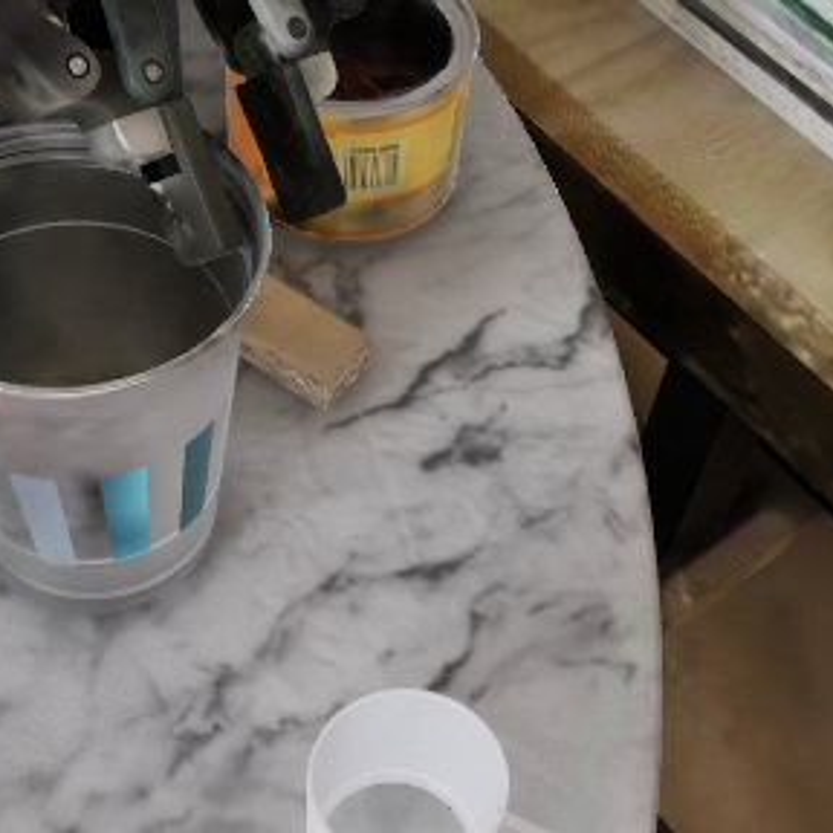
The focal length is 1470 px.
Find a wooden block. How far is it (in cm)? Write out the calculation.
Position in the image: (276, 342)
Edges: (278, 381), (324, 309)
Span in the image = √((324 − 278)² + (381 − 309)²) = 85 px
Real span ≈ 2.8 cm
Distance from the camera = focal length × real span ÷ span in the image = 1470 × 2.8 ÷ 85 = 48.4 cm
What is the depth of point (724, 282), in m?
0.60
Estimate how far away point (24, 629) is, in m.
0.41
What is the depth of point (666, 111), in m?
0.62
